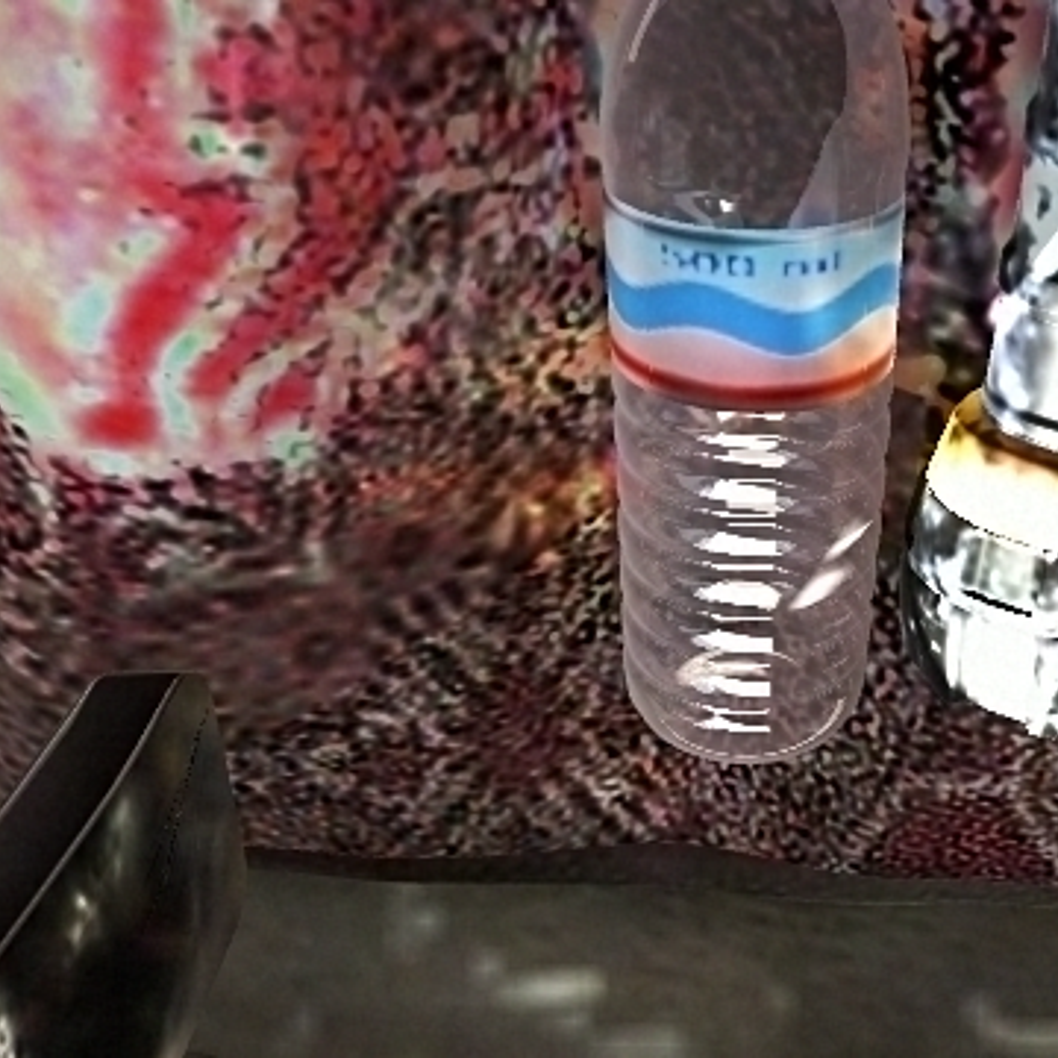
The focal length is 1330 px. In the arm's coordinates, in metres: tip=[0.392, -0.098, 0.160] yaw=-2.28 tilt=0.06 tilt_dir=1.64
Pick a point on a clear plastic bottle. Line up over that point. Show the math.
Clear plastic bottle: pixel (721, 615)
Going straight down, the gripper lands at: (739, 202)
Offset right in the image ~ -0.003 m
Offset up in the image ~ -0.092 m
Image right, in the arm's axes = (cos(yaw), sin(yaw)) = (cos(-2.28), sin(-2.28)) = (-0.651, -0.759)
Image up, in the arm's axes = (-sin(yaw), cos(yaw)) = (0.759, -0.651)
Move = offset right * image right + offset up * image up = -0.003 * (-0.651, -0.759) + (-0.092) * (0.759, -0.651) = (-0.068, 0.062) m
Goal = tip + move = (0.392, -0.098) + (-0.068, 0.062) = (0.324, -0.036) m
Length of the move = sqrt((-0.068)**2 + 0.062**2) = 0.092 m
Lined up to begin with (within 0.02 m)? 0.092 >= 0.02, so no
